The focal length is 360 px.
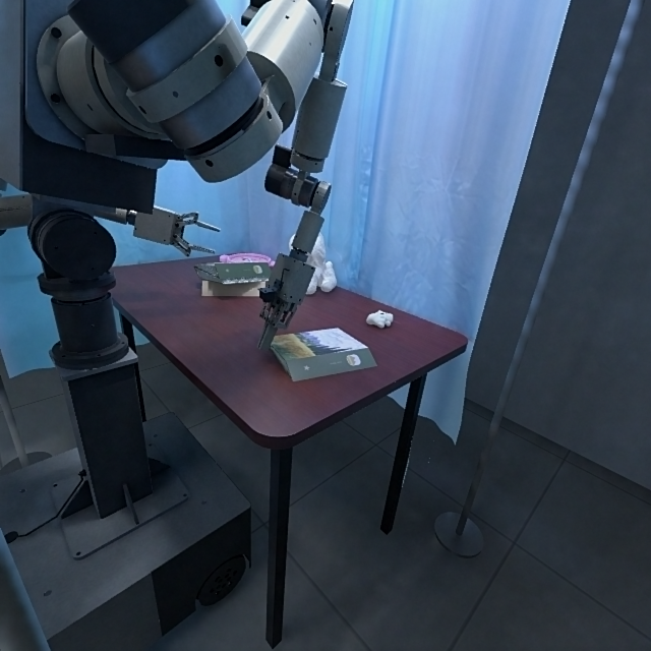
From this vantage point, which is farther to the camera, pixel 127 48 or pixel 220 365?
pixel 220 365

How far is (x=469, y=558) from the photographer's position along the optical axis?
3.790ft

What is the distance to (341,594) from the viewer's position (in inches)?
40.46

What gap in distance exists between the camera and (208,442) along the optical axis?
1529 millimetres

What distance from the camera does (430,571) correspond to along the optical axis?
3.640 ft

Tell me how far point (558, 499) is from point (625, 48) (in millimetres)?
1446

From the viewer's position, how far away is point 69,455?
1.027 metres

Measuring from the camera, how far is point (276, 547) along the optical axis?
745mm

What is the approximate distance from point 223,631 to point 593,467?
1594 mm

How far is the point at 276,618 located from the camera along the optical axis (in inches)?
33.58

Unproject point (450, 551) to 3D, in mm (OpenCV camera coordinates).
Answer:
(405, 735, 1169)

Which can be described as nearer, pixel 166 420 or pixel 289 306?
pixel 289 306

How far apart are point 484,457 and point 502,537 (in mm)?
391

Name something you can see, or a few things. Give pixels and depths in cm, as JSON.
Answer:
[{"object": "photo album", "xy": [298, 347], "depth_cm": 76.3}]

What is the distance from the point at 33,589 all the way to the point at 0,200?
2.682 ft

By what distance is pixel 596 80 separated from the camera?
1.326 meters

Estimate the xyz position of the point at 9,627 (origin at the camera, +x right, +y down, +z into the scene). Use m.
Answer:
(-0.207, 0.198, 0.236)

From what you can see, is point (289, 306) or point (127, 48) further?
point (289, 306)
